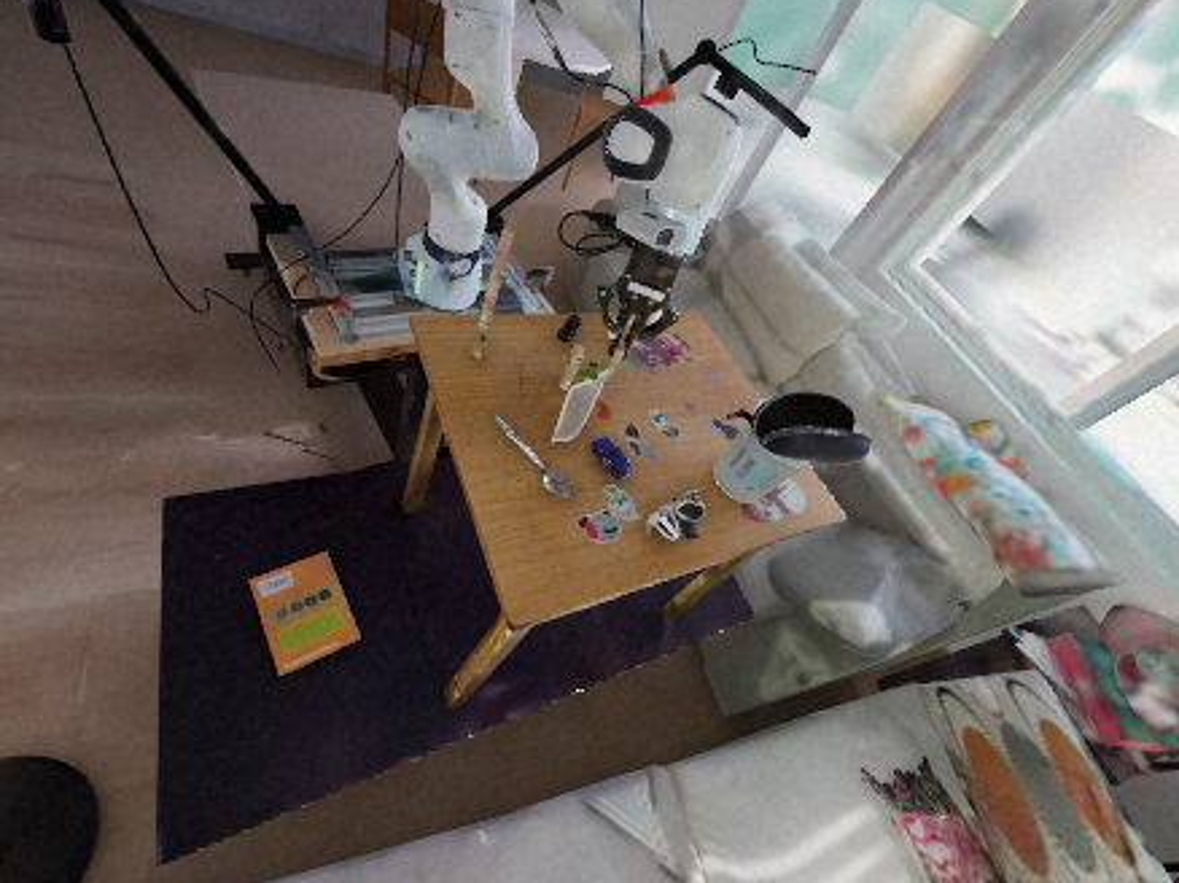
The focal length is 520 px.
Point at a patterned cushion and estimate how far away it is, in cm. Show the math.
Position in the image: (1061, 806)
Opposite edges: (985, 840), (1100, 768)
Span in pixels = √((1100 − 985)² + (840 − 768)²) = 136 px
Actual span ≈ 29.1 cm
Distance = focal length × actual span ÷ span in pixels = 520 × 29.1 ÷ 136 = 111.3 cm
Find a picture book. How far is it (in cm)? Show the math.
Position in the image: (286, 601)
Opposite edges: (285, 565), (320, 657)
Span in pixels = √((320 − 285)² + (657 − 565)²) = 98 px
Actual span ≈ 19.3 cm
Distance = focal length × actual span ÷ span in pixels = 520 × 19.3 ÷ 98 = 102.4 cm
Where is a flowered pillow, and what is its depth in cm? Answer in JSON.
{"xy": [997, 510], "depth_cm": 146.6}
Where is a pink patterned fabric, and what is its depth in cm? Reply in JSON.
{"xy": [951, 841], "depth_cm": 110.7}
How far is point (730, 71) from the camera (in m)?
1.100
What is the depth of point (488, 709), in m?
0.992
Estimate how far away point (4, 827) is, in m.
0.926
